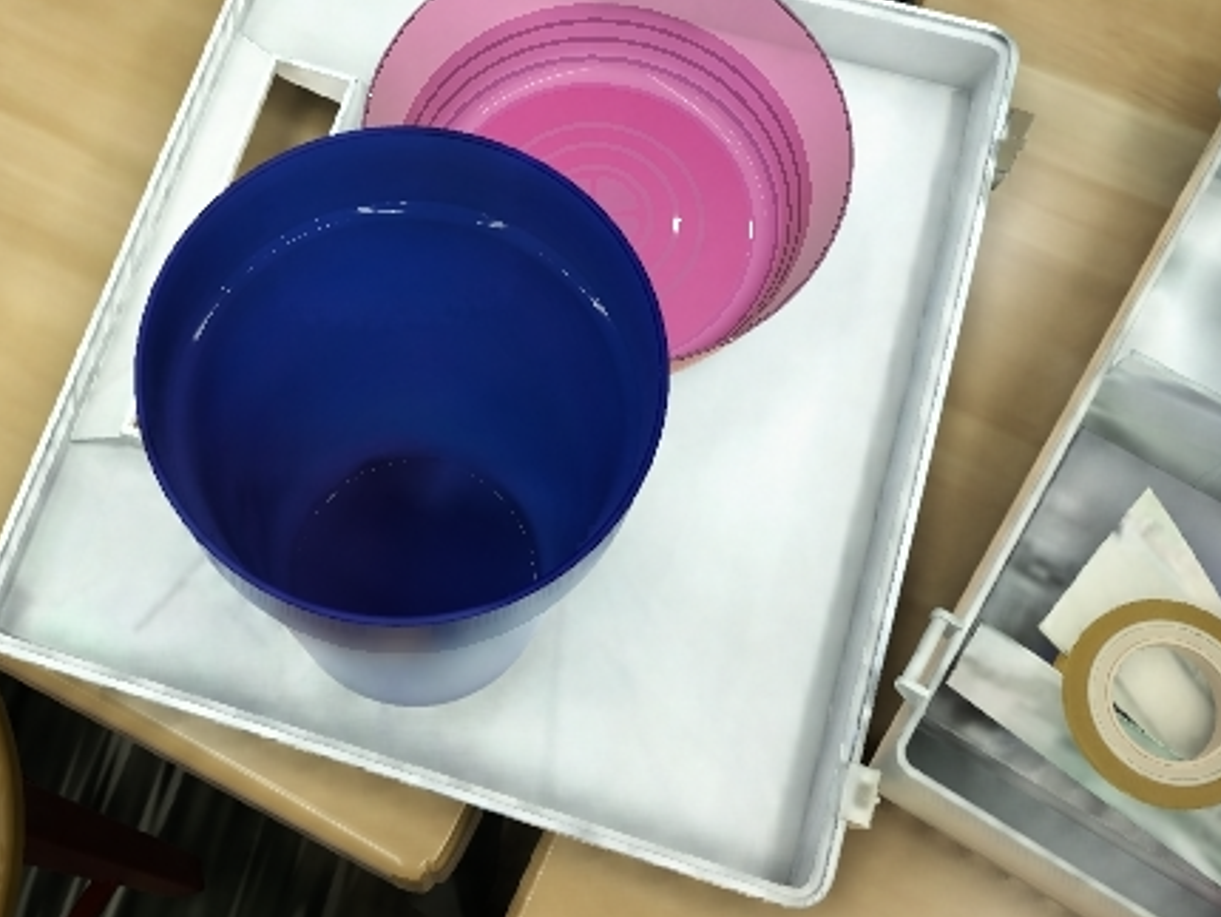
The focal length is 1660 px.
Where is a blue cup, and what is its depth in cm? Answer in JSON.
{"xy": [492, 327], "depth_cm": 34.4}
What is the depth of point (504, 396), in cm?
36.9
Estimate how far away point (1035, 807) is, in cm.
38.9
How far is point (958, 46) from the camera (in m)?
0.440
